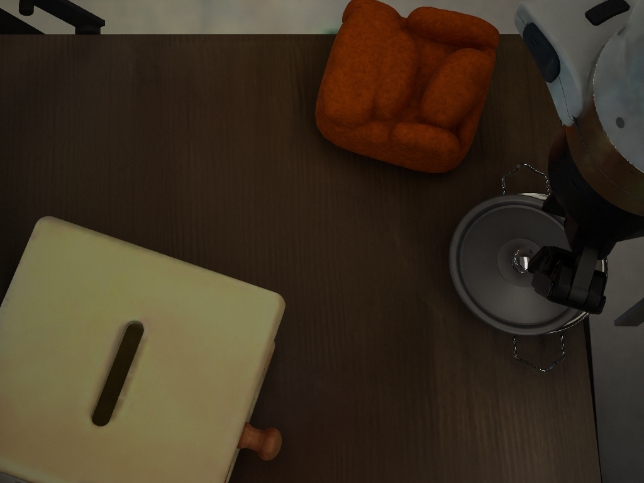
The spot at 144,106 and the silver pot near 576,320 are 331 mm apart.
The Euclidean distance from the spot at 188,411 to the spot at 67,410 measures 68 mm.
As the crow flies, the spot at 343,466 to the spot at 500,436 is 107 mm.
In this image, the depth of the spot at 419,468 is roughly 825 mm.
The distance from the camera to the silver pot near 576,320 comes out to 833 mm.
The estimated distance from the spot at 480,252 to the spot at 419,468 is 148 mm.
